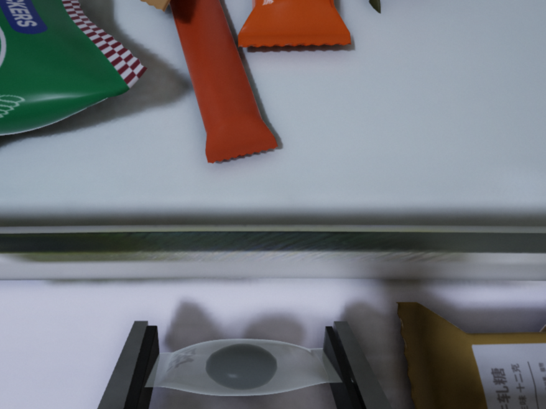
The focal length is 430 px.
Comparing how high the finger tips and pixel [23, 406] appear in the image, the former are higher.
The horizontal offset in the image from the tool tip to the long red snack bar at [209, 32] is 1.3 cm to the left.
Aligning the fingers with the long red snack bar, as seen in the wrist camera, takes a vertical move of 8.8 cm up.
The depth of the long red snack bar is 20.0 cm.
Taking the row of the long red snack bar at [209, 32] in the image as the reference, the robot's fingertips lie below it.
